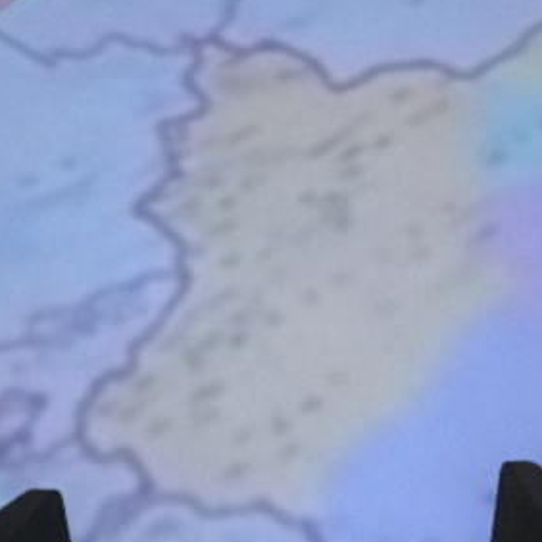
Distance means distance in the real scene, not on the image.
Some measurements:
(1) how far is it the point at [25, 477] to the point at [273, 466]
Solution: roughly 4 centimetres
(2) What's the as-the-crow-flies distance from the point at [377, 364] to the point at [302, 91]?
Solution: roughly 5 centimetres
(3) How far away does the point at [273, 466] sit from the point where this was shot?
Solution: roughly 14 centimetres
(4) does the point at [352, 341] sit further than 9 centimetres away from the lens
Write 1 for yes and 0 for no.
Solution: 1
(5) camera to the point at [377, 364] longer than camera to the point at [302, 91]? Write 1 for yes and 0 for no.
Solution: 0
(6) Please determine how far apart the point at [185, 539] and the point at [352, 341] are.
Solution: roughly 4 centimetres
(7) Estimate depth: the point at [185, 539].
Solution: roughly 13 centimetres
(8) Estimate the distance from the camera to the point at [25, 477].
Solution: roughly 14 centimetres
